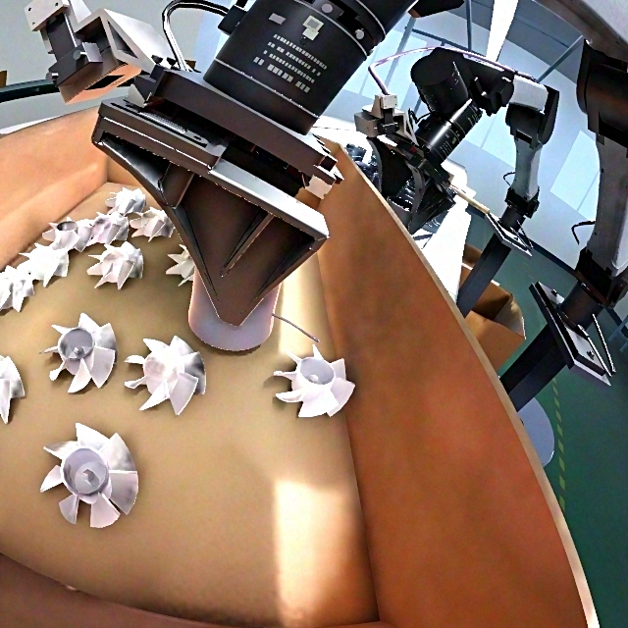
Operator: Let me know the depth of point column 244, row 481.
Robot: 14.0 centimeters
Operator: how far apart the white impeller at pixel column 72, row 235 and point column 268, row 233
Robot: 19.3 centimeters
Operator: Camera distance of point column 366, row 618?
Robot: 9.9 centimeters
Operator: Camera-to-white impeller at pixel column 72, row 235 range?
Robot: 20.6 centimeters
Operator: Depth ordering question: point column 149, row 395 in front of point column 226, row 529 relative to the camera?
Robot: no
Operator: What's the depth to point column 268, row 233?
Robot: 13.6 centimeters
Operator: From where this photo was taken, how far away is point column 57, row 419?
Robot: 12.4 centimeters
